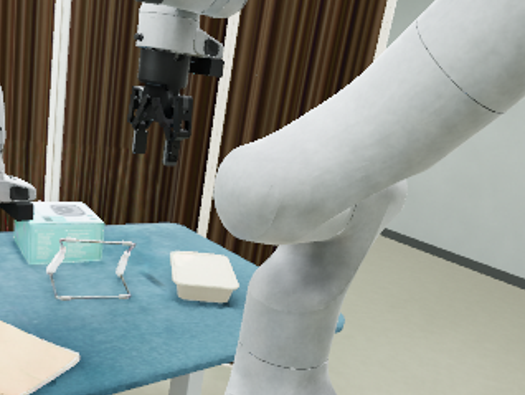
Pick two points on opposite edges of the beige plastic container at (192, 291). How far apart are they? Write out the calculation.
Physical size ≈ 10.8 cm
Edges: (178, 291), (229, 297)
Apparent size = √((229 - 178)² + (297 - 291)²) = 51 px
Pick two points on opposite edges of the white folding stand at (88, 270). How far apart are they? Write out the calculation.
Physical size ≈ 16.1 cm
Edges: (47, 268), (123, 272)
Apparent size = √((123 - 47)² + (272 - 268)²) = 76 px
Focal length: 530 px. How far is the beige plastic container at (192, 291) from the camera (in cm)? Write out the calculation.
Depth = focal length × physical size / apparent size = 530 × 10.8 / 51 = 112.2 cm
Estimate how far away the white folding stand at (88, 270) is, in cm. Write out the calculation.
Depth = focal length × physical size / apparent size = 530 × 16.1 / 76 = 112.3 cm
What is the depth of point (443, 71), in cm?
41.5
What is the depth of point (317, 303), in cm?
57.6
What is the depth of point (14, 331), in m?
0.87
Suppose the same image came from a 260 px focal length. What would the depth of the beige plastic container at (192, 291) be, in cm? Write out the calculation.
Depth = focal length × physical size / apparent size = 260 × 10.8 / 51 = 55.1 cm
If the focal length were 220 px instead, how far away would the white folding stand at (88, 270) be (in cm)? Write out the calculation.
Depth = focal length × physical size / apparent size = 220 × 16.1 / 76 = 46.6 cm
